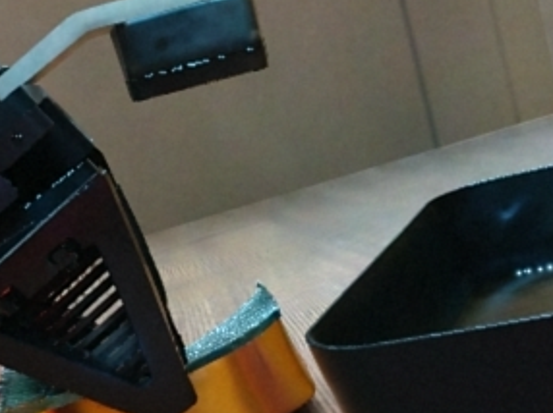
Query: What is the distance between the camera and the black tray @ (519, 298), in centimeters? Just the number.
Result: 36.6
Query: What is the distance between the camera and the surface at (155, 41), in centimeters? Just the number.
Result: 30.4
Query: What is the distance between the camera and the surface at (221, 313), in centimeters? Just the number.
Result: 51.8
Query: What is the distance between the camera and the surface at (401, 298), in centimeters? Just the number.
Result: 31.9
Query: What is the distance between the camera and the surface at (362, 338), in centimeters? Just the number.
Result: 28.1
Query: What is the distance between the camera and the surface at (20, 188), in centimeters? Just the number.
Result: 30.0
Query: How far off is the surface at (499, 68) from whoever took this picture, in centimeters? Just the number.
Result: 93.0
